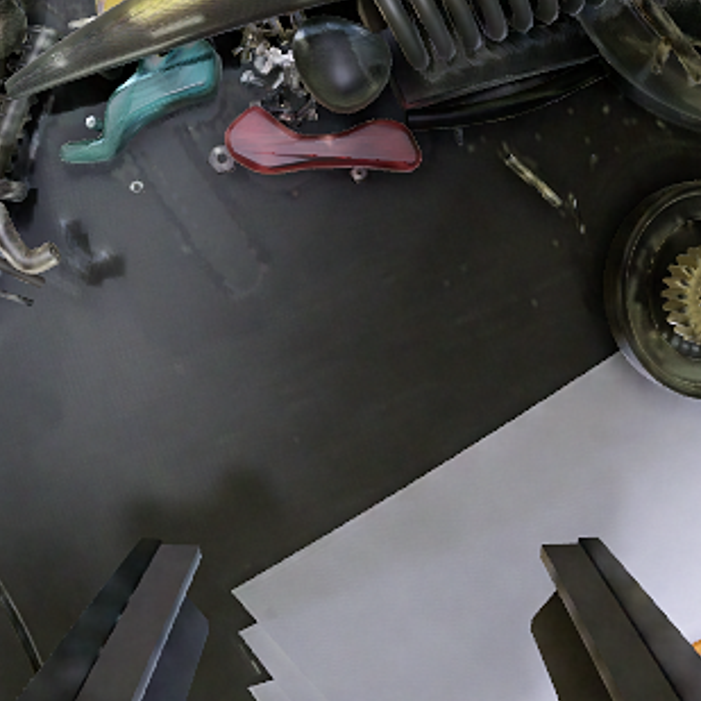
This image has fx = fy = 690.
Work out how far the spot at pixel x=613, y=85 is from the red curved bracket at x=268, y=155. Round it.
=> About 0.11 m apart.
What's the z-distance of the teal curved bracket at x=166, y=94 from the camera? Round it.
=> About 0.17 m from the camera.
Give me the depth of the red curved bracket at x=268, y=155. Round it.
=> Depth: 0.18 m.
i need the depth for the spot at pixel x=341, y=683
Round it.
=> Maybe 0.23 m.
In this picture, how far from the camera is the spot at pixel x=572, y=57? Round it.
=> It's roughly 0.18 m from the lens.
